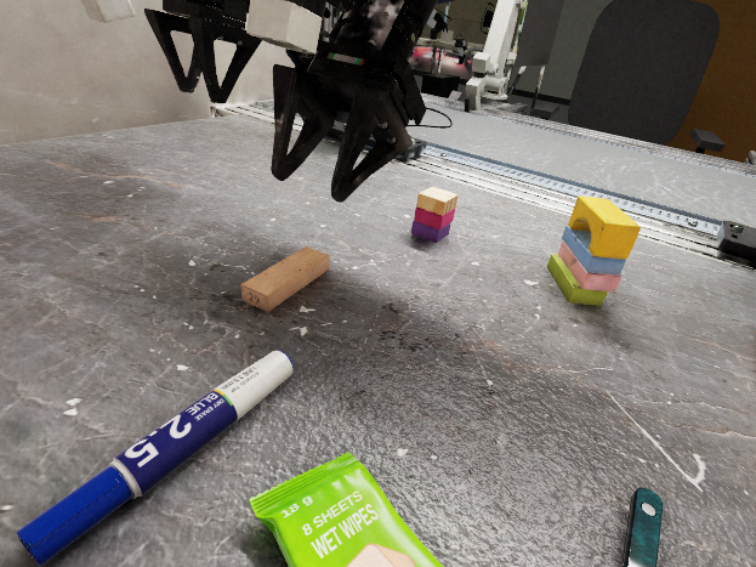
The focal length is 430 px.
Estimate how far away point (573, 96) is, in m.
1.902
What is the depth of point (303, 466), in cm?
21.0
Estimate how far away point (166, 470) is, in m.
0.192
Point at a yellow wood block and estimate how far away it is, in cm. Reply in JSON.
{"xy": [606, 216], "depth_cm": 33.7}
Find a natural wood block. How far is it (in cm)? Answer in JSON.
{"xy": [305, 270], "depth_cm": 33.6}
